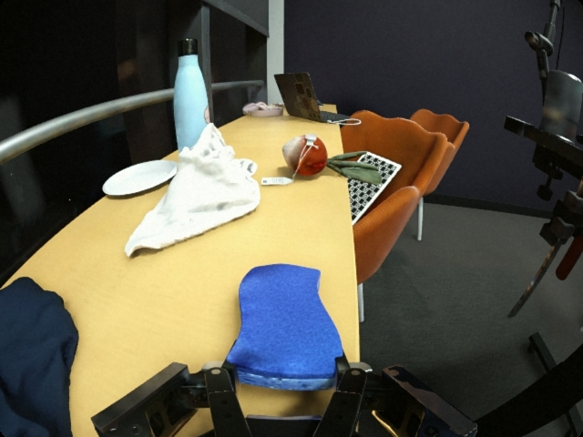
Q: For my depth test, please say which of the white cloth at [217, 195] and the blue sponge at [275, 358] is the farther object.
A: white cloth
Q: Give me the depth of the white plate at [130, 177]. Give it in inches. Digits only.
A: 18.5
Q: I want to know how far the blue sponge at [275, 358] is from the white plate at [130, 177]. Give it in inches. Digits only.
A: 20.6
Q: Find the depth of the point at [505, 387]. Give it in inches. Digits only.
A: 23.3
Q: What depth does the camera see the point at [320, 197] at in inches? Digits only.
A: 14.8
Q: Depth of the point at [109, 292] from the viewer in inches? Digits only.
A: 7.9
